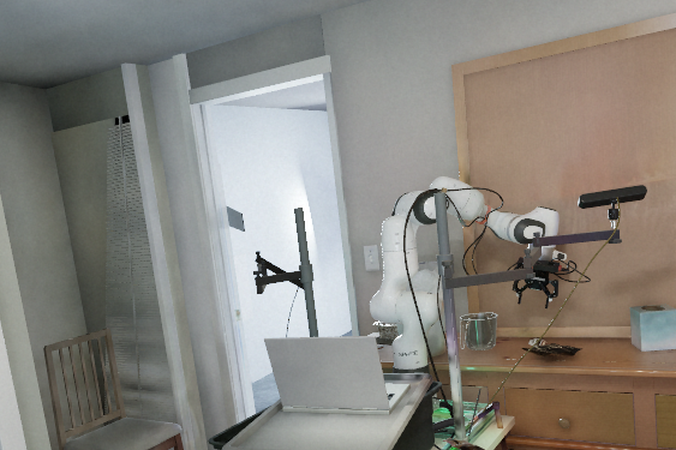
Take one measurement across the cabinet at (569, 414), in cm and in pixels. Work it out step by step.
True size ~ 17.1 cm
Edges: (568, 439), (570, 390)
Size in pixels = sqrt((570 - 568)**2 + (439 - 390)**2) = 49 px
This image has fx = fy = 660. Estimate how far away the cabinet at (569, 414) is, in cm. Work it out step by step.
Distance from the camera = focal length * true size / size in pixels = 660 * 17.1 / 49 = 230.3 cm
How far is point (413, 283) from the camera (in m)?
2.369
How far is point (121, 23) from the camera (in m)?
2.584
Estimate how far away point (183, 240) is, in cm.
354.3
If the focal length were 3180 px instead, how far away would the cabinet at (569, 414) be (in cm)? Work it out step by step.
Distance from the camera = focal length * true size / size in pixels = 3180 * 17.1 / 49 = 1109.8 cm
